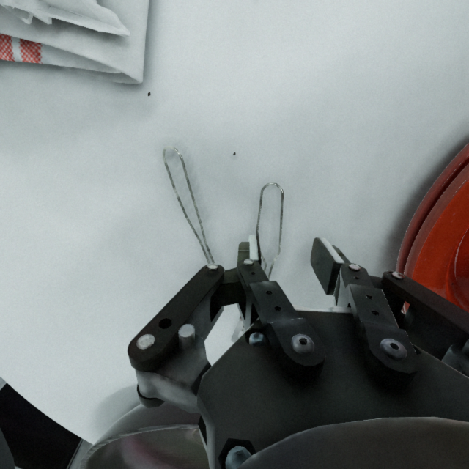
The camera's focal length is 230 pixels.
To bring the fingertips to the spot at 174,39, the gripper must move 7 centimetres left, 13 centimetres up and 2 centimetres forward.
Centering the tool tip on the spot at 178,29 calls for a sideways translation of 7 centimetres left.
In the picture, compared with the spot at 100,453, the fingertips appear higher.
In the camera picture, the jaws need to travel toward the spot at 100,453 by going down.
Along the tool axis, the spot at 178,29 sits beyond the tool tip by 2 centimetres.
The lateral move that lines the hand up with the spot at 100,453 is 21 centimetres left.
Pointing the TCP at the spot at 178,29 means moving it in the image up.
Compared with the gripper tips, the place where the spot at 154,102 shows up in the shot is higher.
